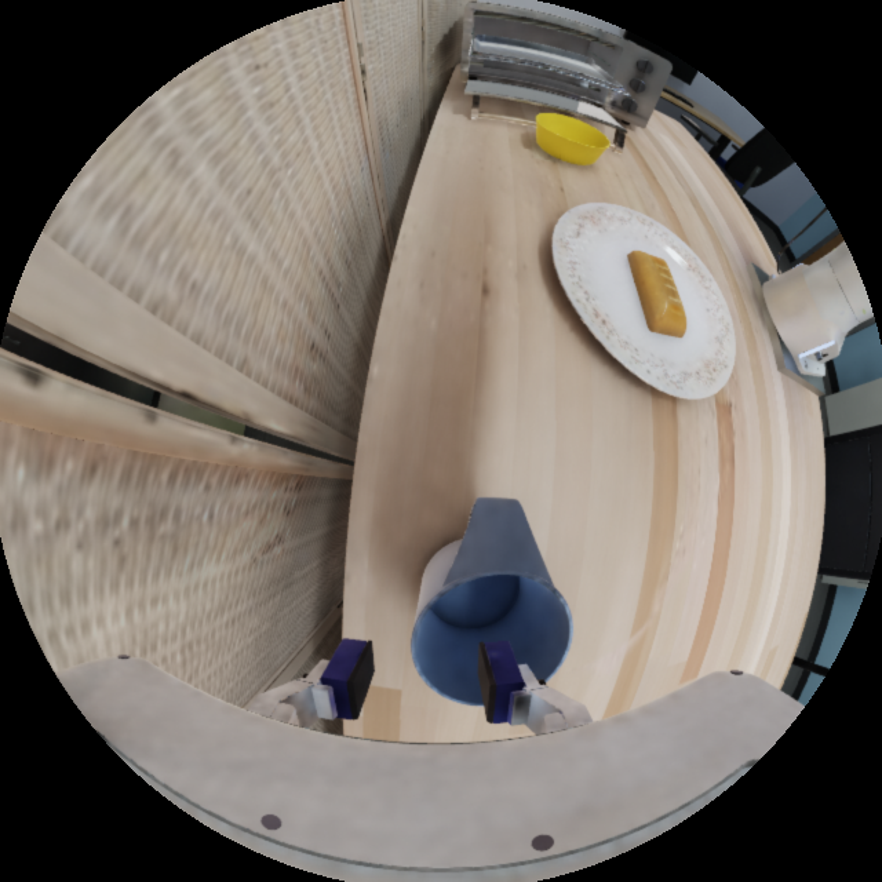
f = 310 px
How far is the blue cup seen at x=480, y=602 displaced sideways from the gripper fingers? Report lengths in cm. A rough figure will do. Digits only. Positive means left. -4
Give the lateral move that would center the gripper on the white dish seen at x=655, y=359. Report lengths in cm. A rough figure will do. Digits only. Use signs: + is left. -21
hmm, the spot at x=500, y=525... left of my hand or right? right
